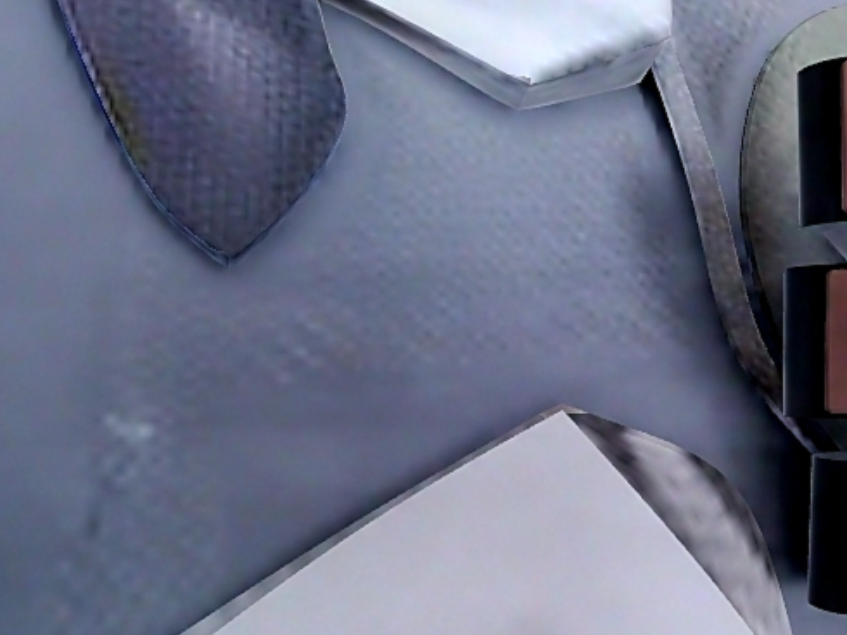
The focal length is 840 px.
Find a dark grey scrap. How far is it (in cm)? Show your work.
Pixel: (192, 109)
Edges: (98, 100), (319, 6)
Size in pixels = √((319 - 98)² + (100 - 6)²) = 240 px
Actual size ≈ 4.2 cm
Distance from the camera = focal length × actual size / size in pixels = 840 × 4.2 / 240 = 14.7 cm
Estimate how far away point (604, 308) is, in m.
0.160
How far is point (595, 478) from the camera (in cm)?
14.3
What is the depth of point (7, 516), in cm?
11.4
